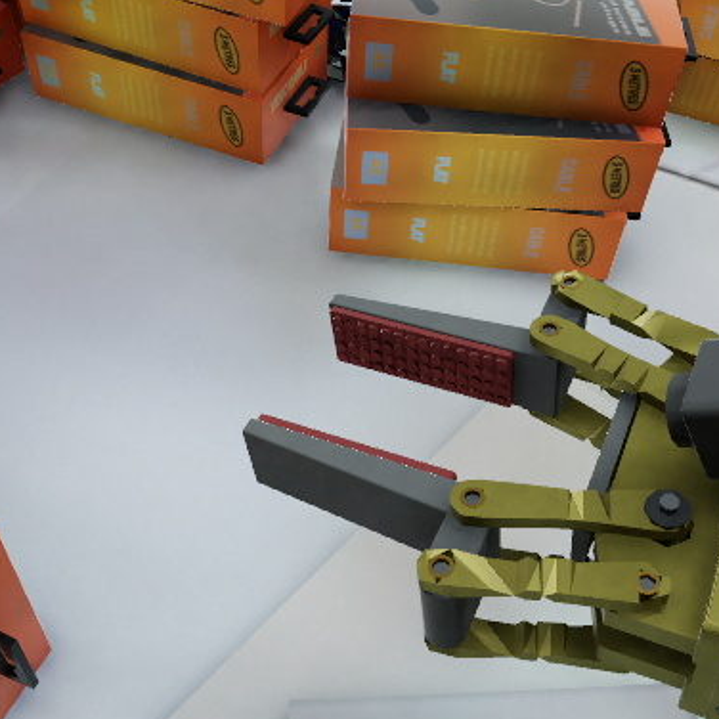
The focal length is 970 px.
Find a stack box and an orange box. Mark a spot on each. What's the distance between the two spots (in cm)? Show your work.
Stack box: pixel (94, 14), depth ≈ 56.2 cm
Orange box: pixel (438, 140), depth ≈ 47.8 cm
Difference in the image plane ≈ 21.6 cm
Depth difference = 56.2 - 47.8 = 8.4 cm
Total distance = √(difference in the image plane² + depth difference²) = √(21.6² + 8.4²) = 23.2 cm
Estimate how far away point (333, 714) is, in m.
0.371
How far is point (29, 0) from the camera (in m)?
0.573
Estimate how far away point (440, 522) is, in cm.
23.6
